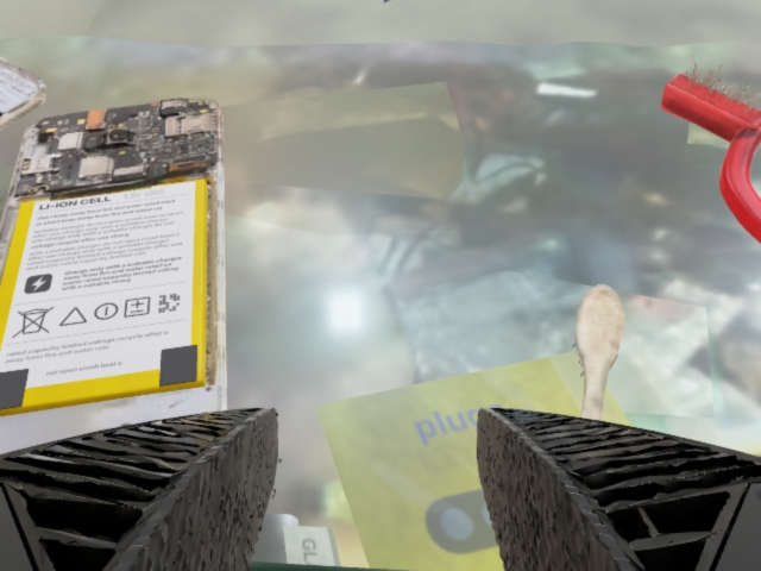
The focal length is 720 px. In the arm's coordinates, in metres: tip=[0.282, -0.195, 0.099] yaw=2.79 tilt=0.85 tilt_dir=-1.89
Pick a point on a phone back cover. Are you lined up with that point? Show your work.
Phone back cover: at (17, 114)
Spot straight below the gripper: (389, 565)
Gap right in the image ≈ -0.151 m
Gap up in the image ≈ 0.181 m
Image right, in the arm's axes = (cos(yaw), sin(yaw)) = (cos(2.79), sin(2.79)) = (-0.939, 0.344)
Image up, in the arm's axes = (-sin(yaw), cos(yaw)) = (-0.344, -0.939)
Move = gap right * image right + gap up * image up = -0.151 * (-0.939, 0.344) + 0.181 * (-0.344, -0.939) = (0.080, -0.222) m
Goal = tip + move = (0.282, -0.195) + (0.080, -0.222) = (0.362, -0.417) m
Length of the move = sqrt(0.080^2 + (-0.222)^2) = 0.236 m
Lined up (within 0.02 m)? 0.236 >= 0.02, so no
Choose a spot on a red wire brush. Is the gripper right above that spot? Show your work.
Red wire brush: at (693, 100)
Spot straight below the gripper: (389, 565)
Gap right in the image ≈ 0.115 m
Gap up in the image ≈ 0.165 m
Image right, in the arm's axes = (cos(yaw), sin(yaw)) = (cos(2.79), sin(2.79)) = (-0.939, 0.344)
Image up, in the arm's axes = (-sin(yaw), cos(yaw)) = (-0.344, -0.939)
Move = gap right * image right + gap up * image up = 0.115 * (-0.939, 0.344) + 0.165 * (-0.344, -0.939) = (-0.165, -0.115) m
Goal = tip + move = (0.282, -0.195) + (-0.165, -0.115) = (0.117, -0.310) m
Length of the move = sqrt((-0.165)^2 + (-0.115)^2) = 0.201 m
Lined up (within 0.02 m)? 0.201 >= 0.02, so no
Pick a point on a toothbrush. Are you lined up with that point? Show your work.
Toothbrush: at (591, 331)
Spot straight below the gripper: (389, 565)
Gap right in the image ≈ 0.057 m
Gap up in the image ≈ 0.058 m
Image right, in the arm's axes = (cos(yaw), sin(yaw)) = (cos(2.79), sin(2.79)) = (-0.939, 0.344)
Image up, in the arm's axes = (-sin(yaw), cos(yaw)) = (-0.344, -0.939)
Move = gap right * image right + gap up * image up = 0.057 * (-0.939, 0.344) + 0.058 * (-0.344, -0.939) = (-0.073, -0.035) m
Goal = tip + move = (0.282, -0.195) + (-0.073, -0.035) = (0.209, -0.230) m
Length of the move = sqrt((-0.073)^2 + (-0.035)^2) = 0.081 m
Lined up (within 0.02 m)? 0.081 >= 0.02, so no
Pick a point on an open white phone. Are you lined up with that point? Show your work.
Open white phone: at (113, 284)
Spot straight below the gripper: (389, 565)
Gap right in the image ≈ -0.087 m
Gap up in the image ≈ 0.085 m
Image right, in the arm's axes = (cos(yaw), sin(yaw)) = (cos(2.79), sin(2.79)) = (-0.939, 0.344)
Image up, in the arm's axes = (-sin(yaw), cos(yaw)) = (-0.344, -0.939)
Move = gap right * image right + gap up * image up = -0.087 * (-0.939, 0.344) + 0.085 * (-0.344, -0.939) = (0.052, -0.110) m
Goal = tip + move = (0.282, -0.195) + (0.052, -0.110) = (0.334, -0.305) m
Length of the move = sqrt(0.052^2 + (-0.110)^2) = 0.122 m
Lined up (within 0.02 m)? 0.122 >= 0.02, so no
